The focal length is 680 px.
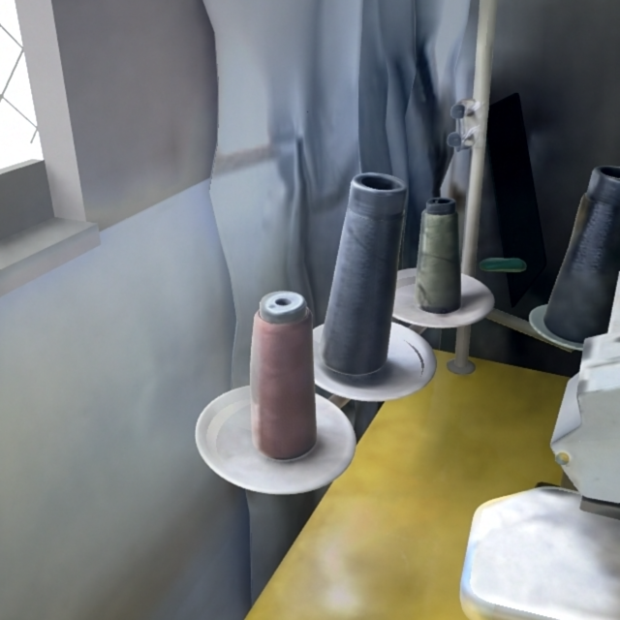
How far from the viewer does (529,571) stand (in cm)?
38.1

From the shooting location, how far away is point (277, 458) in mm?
510

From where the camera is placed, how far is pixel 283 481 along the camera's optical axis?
1.605 ft

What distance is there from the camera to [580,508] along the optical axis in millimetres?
417

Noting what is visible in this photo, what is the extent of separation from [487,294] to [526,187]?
476mm

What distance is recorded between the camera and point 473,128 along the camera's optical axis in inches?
27.55

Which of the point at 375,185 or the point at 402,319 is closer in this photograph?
the point at 375,185

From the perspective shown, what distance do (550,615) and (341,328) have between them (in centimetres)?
28.1

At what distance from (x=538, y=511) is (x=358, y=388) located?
0.662 ft

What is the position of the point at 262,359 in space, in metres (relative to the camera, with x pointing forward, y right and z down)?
(0.477, -0.034, 0.035)

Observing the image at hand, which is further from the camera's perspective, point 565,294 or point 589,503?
point 565,294

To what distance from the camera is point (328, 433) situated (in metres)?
0.540

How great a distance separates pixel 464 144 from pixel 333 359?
0.926 feet

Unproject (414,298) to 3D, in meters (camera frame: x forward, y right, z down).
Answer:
(0.710, 0.109, -0.012)

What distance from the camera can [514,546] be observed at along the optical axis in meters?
0.399

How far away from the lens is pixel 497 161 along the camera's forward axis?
1125 millimetres

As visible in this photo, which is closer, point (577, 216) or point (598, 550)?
point (598, 550)
